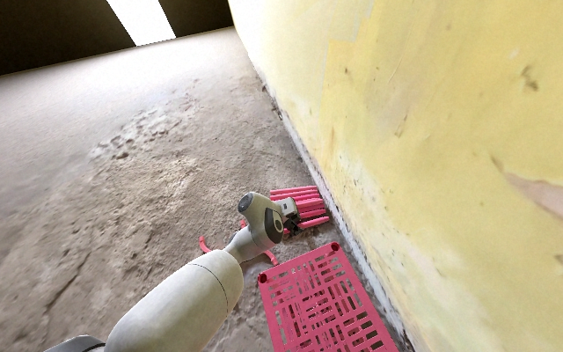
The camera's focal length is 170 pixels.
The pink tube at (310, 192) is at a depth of 85 centimetres.
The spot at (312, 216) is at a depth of 79 centimetres.
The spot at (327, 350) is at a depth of 33 centimetres.
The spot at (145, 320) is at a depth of 18 centimetres.
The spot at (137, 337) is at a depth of 17 centimetres.
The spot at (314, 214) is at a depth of 79 centimetres.
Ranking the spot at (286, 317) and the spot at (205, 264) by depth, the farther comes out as the spot at (286, 317).
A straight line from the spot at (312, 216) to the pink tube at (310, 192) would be 12 centimetres long.
